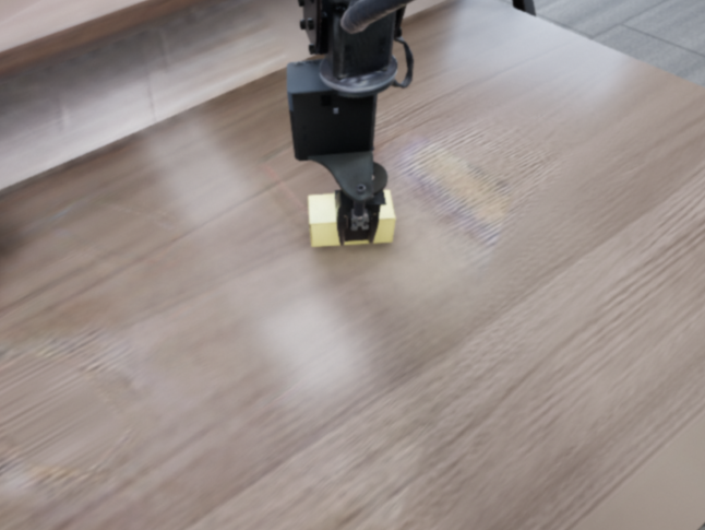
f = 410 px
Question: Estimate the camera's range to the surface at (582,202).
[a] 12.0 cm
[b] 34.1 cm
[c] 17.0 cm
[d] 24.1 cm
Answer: [b] 34.1 cm

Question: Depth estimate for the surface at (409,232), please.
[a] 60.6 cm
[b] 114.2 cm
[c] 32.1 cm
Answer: [c] 32.1 cm

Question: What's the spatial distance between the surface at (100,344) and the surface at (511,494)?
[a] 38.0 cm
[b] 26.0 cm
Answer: [b] 26.0 cm

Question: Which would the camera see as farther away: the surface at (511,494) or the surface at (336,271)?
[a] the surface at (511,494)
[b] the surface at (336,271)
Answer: [b] the surface at (336,271)

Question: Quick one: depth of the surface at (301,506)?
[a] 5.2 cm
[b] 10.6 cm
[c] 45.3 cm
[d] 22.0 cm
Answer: [d] 22.0 cm

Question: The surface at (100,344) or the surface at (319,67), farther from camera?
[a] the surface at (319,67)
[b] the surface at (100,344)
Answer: [b] the surface at (100,344)

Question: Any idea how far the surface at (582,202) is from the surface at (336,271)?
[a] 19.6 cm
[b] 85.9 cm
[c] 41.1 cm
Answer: [a] 19.6 cm

